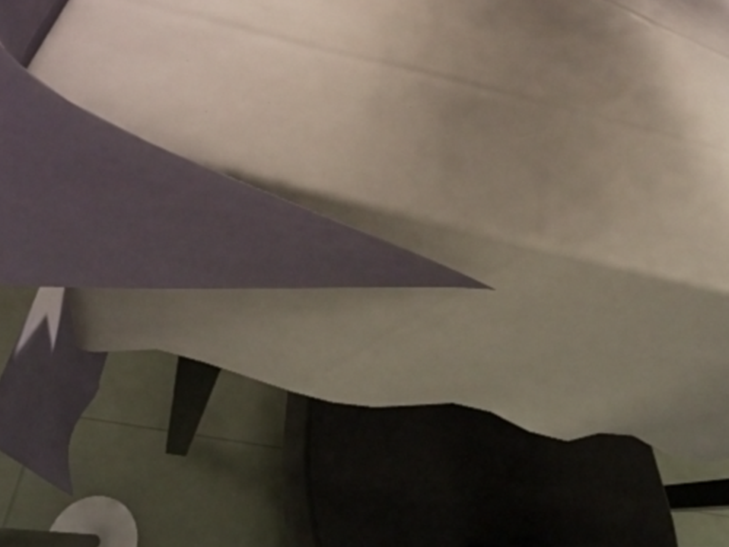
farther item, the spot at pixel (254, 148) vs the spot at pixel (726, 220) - the spot at pixel (726, 220)
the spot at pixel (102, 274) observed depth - 6cm
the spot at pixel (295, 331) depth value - 18cm
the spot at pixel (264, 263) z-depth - 8cm
